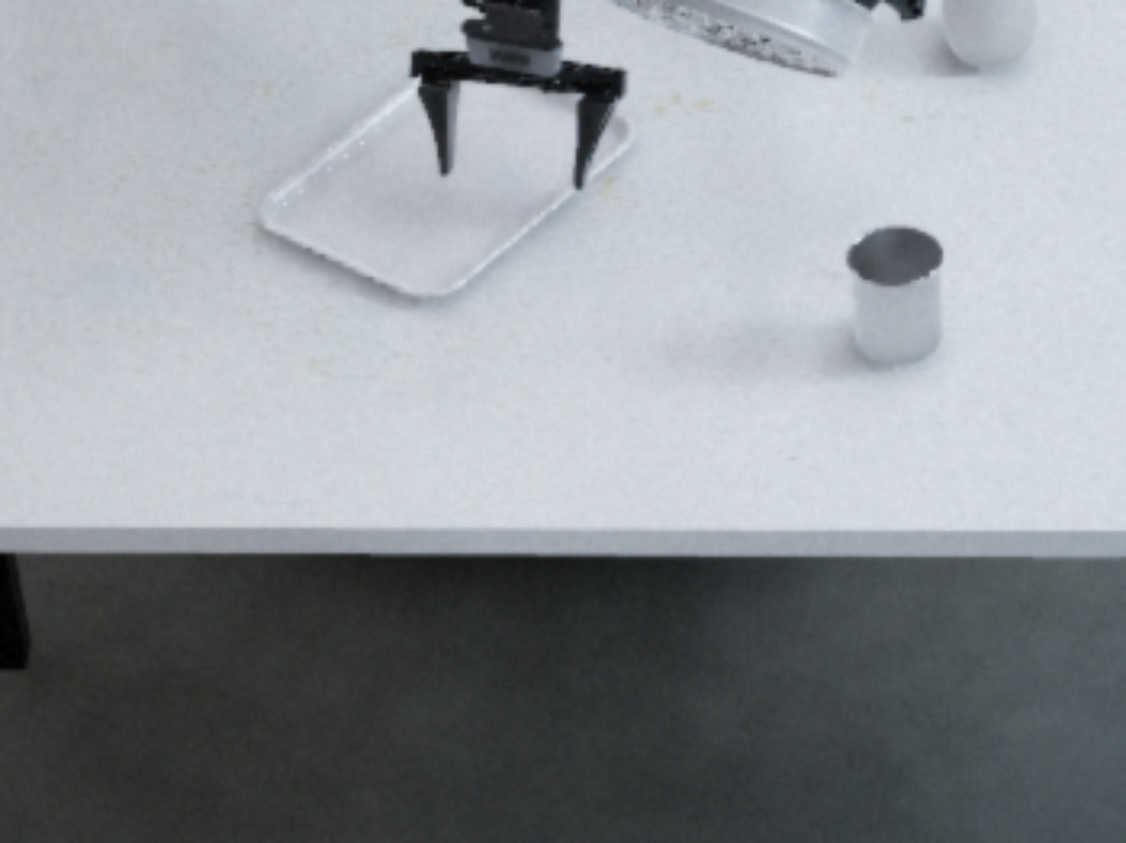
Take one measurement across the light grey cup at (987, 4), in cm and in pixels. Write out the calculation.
Physical span ≈ 7.3 cm
Opposite edges: (943, 4), (1039, 4)
Span in the image = 1039 - 943 = 96 px
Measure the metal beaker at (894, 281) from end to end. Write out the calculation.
Physical span ≈ 10.3 cm
Opposite edges: (894, 225), (894, 365)
Span in the image = 365 - 225 = 140 px
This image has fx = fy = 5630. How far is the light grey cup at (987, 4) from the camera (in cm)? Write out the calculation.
Distance from the camera = focal length × physical span / span in the image = 5630 × 7.3 / 96 = 428.1 cm
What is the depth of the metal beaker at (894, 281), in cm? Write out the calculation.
Distance from the camera = focal length × physical span / span in the image = 5630 × 10.3 / 140 = 414.2 cm
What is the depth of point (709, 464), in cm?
404.2
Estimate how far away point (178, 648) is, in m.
5.065
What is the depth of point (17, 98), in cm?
449.9
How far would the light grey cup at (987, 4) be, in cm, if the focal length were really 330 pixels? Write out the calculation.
Distance from the camera = focal length × physical span / span in the image = 330 × 7.3 / 96 = 25.1 cm
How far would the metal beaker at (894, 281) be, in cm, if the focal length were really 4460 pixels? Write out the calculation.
Distance from the camera = focal length × physical span / span in the image = 4460 × 10.3 / 140 = 328.1 cm
